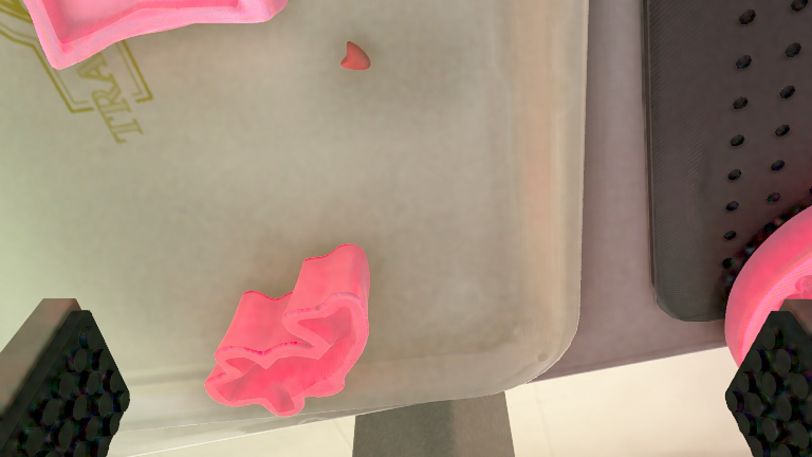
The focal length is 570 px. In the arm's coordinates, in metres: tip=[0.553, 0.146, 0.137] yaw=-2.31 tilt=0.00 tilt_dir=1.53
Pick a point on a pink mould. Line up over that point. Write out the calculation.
Pink mould: at (303, 323)
Going straight down, the gripper lands at: (418, 76)
Gap right in the image ≈ -0.037 m
Gap up in the image ≈ -0.075 m
Image right, in the arm's axes = (cos(yaw), sin(yaw)) = (cos(-2.31), sin(-2.31)) = (-0.674, -0.739)
Image up, in the arm's axes = (-sin(yaw), cos(yaw)) = (0.739, -0.674)
Move = gap right · image right + gap up · image up = -0.037 · (-0.674, -0.739) + (-0.075) · (0.739, -0.674) = (-0.030, 0.078) m
New position = tip + move = (0.553, 0.146) + (-0.030, 0.078) = (0.523, 0.224) m
Distance to move = √((-0.030)² + 0.078²) = 0.084 m
Lined up to begin with (within 0.02 m)? 0.084 ≥ 0.02, so no
